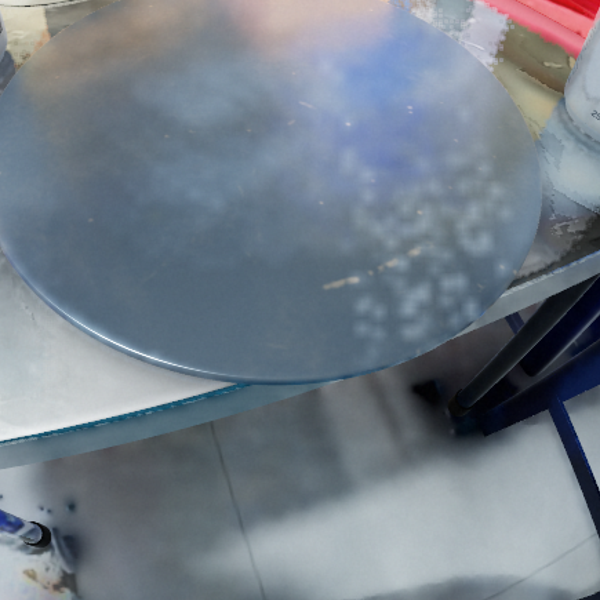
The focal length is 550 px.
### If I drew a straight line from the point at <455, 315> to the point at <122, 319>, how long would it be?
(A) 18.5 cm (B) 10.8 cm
B

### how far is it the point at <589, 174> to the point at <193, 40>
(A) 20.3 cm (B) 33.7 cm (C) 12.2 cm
A

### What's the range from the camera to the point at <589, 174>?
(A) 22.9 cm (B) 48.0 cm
A

